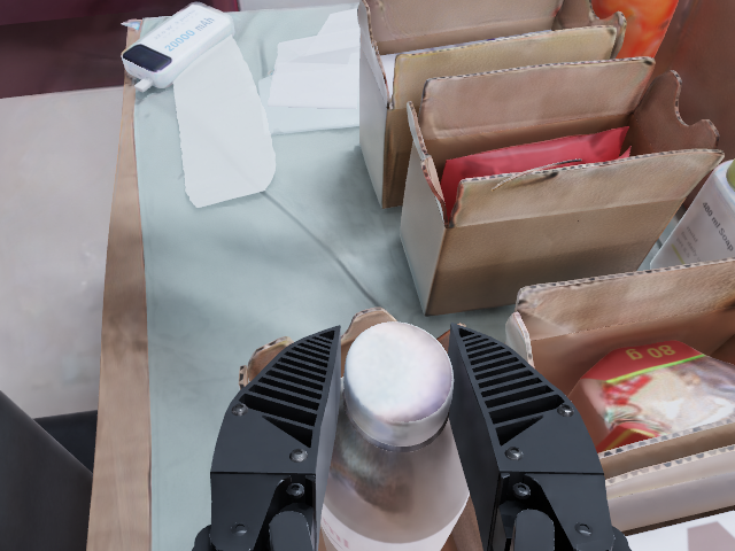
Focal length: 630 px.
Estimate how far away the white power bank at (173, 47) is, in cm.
85.9
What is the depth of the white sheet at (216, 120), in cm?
74.5
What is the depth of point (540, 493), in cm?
13.0
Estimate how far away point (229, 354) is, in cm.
59.3
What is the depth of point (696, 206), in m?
0.56
